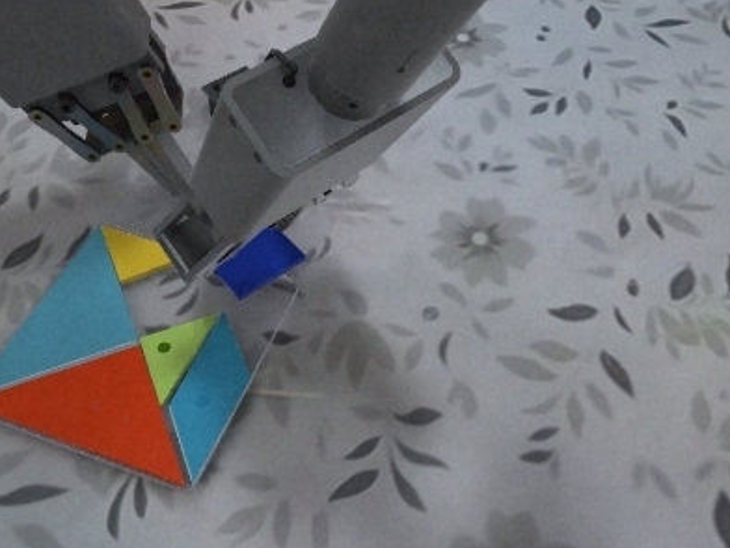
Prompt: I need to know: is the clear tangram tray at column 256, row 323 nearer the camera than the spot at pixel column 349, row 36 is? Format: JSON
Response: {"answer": false}

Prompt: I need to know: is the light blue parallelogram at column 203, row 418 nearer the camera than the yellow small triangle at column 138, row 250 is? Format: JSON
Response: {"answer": true}

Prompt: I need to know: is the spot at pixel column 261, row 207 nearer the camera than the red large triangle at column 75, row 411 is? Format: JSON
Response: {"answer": true}

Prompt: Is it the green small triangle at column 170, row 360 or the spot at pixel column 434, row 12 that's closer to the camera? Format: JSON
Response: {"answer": "spot at pixel column 434, row 12"}

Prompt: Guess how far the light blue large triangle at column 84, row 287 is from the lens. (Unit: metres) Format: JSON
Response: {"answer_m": 0.521}

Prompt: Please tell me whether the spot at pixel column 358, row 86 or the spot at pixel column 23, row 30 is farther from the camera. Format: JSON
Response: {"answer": "spot at pixel column 23, row 30"}

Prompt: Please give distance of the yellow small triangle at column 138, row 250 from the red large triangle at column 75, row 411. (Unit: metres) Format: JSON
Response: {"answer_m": 0.116}

